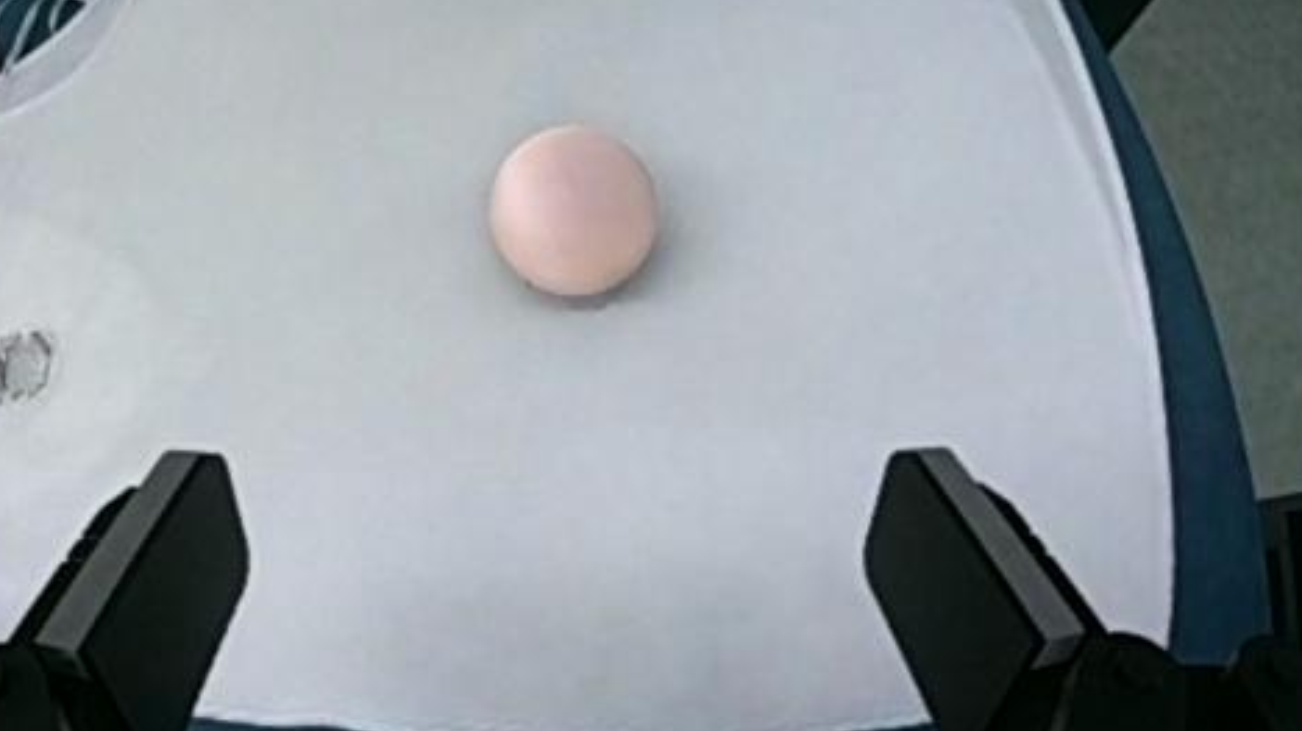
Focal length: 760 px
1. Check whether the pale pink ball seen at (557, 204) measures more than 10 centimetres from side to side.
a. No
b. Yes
a. No
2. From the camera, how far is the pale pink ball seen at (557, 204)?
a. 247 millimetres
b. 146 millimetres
a. 247 millimetres
